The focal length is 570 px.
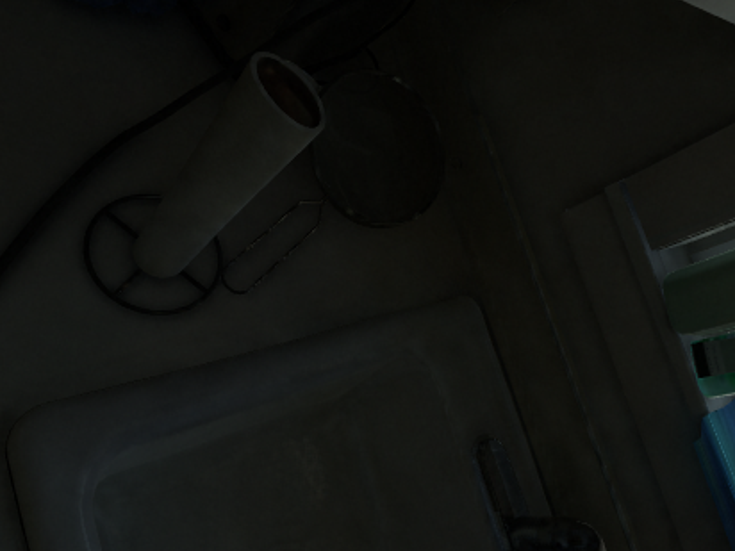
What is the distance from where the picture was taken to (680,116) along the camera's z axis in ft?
1.942

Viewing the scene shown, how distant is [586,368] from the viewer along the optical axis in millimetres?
734

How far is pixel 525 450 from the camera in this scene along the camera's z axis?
2.474 ft

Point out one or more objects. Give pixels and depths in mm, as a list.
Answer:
- paper towel roll [256, 123]: 377 mm
- round kitchen utensil [388, 156]: 779 mm

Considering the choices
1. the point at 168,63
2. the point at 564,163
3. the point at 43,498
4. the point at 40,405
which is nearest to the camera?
the point at 43,498

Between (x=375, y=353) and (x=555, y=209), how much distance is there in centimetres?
30.9

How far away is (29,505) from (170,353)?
159mm

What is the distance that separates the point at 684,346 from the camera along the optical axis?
1.947ft

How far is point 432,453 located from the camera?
0.737m

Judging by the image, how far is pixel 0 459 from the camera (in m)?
0.479

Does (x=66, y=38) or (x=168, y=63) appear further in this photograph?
(x=168, y=63)

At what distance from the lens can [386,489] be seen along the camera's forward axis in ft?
2.662

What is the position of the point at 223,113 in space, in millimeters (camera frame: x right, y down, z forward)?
(-94, -109, 397)

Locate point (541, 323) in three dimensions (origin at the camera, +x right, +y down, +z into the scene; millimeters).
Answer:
(243, 67, 766)

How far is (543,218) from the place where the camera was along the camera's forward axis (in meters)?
0.757

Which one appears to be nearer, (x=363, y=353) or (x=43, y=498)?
(x=43, y=498)

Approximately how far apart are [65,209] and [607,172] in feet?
1.918

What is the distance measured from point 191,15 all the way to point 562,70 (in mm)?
451
